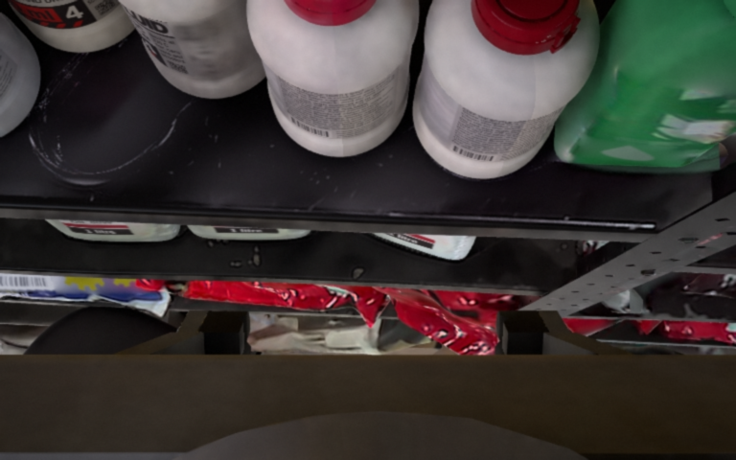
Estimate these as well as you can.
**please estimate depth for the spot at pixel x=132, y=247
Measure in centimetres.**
78 cm

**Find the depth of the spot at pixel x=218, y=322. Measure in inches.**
8 in

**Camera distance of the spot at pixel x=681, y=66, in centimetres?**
34 cm

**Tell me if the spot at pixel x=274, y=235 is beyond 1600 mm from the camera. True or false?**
false

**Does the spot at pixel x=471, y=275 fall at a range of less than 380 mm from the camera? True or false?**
false

